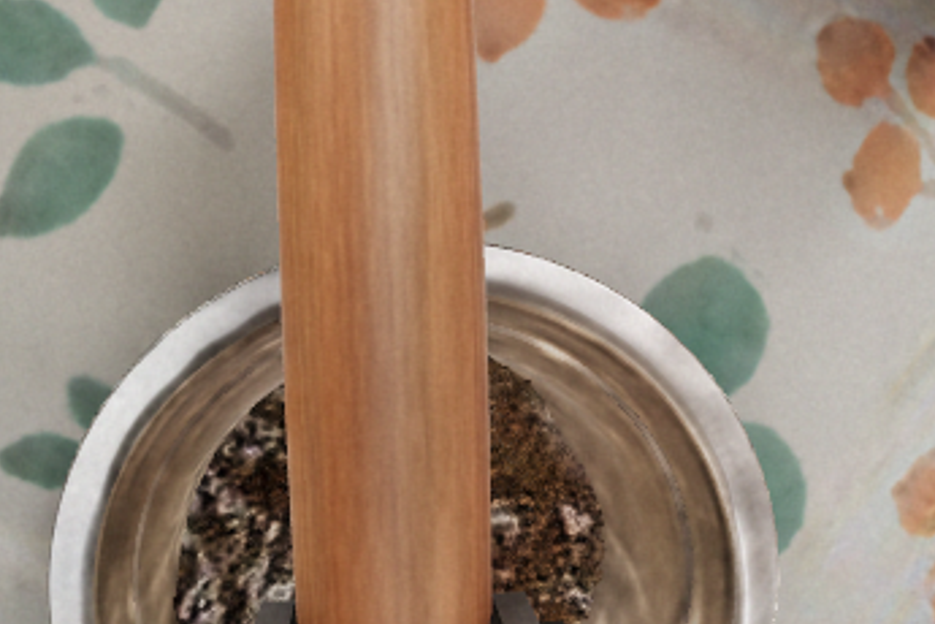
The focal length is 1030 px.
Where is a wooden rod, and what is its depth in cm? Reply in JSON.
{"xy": [380, 267], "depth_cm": 12.2}
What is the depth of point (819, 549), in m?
0.229
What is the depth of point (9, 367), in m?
0.216
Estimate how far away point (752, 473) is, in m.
0.177
